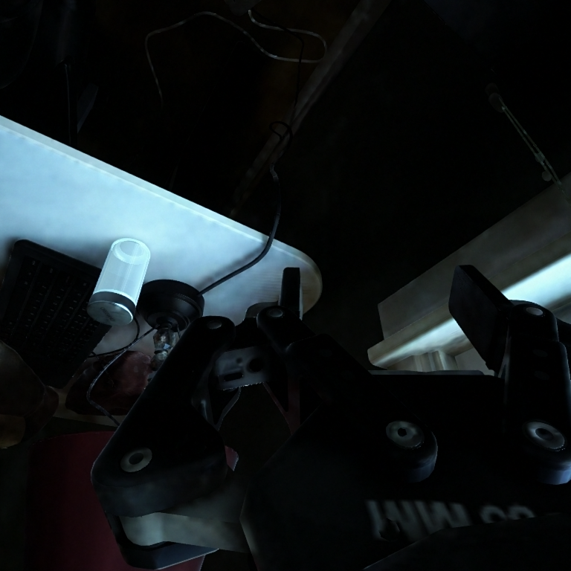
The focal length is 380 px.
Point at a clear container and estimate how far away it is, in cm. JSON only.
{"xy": [122, 267], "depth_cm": 39.4}
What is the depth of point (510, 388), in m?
0.08
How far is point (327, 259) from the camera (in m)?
0.64
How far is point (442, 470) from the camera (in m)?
0.07
